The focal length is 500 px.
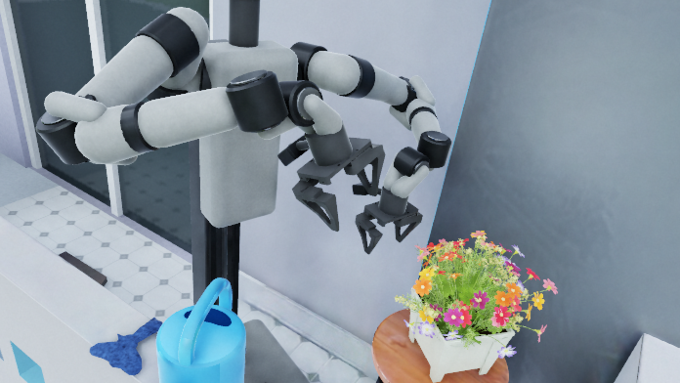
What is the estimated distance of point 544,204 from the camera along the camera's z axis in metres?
1.088

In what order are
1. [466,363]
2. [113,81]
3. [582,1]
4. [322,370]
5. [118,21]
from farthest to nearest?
[118,21]
[322,370]
[466,363]
[582,1]
[113,81]

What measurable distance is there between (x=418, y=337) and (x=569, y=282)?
36.3 cm

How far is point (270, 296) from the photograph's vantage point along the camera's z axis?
2045 mm

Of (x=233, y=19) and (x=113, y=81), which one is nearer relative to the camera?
(x=113, y=81)

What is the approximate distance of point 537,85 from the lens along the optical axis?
3.304ft

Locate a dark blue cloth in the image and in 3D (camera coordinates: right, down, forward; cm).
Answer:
[117,358], at (-37.7, 28.2, 83.9)

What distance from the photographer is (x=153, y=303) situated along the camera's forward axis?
6.839 ft

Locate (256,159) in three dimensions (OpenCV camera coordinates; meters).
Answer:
(-0.187, -0.071, 1.110)

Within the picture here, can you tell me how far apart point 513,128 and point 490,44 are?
0.596 feet

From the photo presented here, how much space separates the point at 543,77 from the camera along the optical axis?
996mm

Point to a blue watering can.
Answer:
(205, 363)

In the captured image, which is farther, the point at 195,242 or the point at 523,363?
the point at 195,242

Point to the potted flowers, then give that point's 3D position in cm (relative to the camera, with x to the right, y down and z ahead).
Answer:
(448, 319), at (19.4, 22.9, 89.0)

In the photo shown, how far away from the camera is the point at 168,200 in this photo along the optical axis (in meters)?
2.333

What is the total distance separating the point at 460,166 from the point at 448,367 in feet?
1.463

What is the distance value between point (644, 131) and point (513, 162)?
9.83 inches

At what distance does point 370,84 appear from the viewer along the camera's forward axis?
1.085 metres

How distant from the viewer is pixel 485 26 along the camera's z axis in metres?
1.021

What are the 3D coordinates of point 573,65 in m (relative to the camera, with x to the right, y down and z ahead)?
(0.447, -0.240, 0.959)
